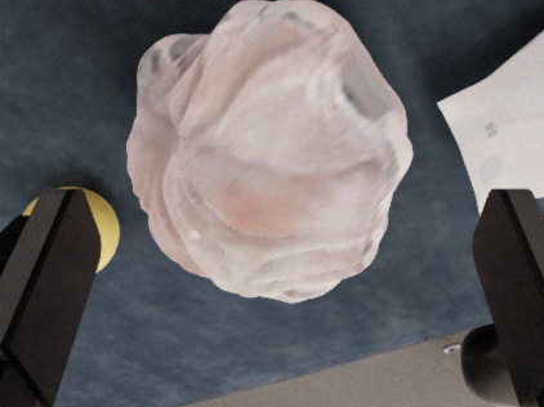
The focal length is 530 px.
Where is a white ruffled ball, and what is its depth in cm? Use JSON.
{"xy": [279, 97], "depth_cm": 16.7}
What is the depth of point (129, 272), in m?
0.35
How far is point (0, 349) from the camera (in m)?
0.08
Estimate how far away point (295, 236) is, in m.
0.18
